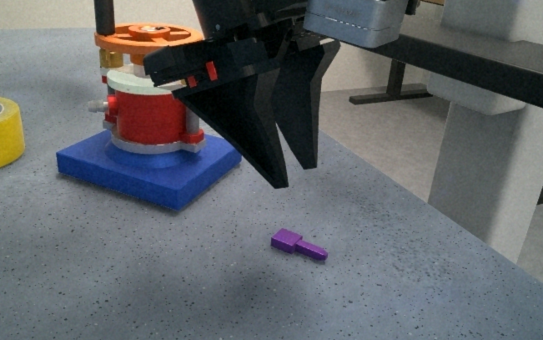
In camera coordinates, the key seen at [283, 243] has a depth of 393 millimetres.
Relative to the camera, the stator seen at [137, 118] sits at a depth of 446 millimetres.
Comparing the point at [54, 68] with the point at [423, 261], the nearer to the camera is the point at [423, 261].
From the viewpoint of this photo, the point at [224, 155] is 493 millimetres away.
The actual distance between the point at [54, 68] and the stator seen at [137, 118] is close to 447 millimetres.
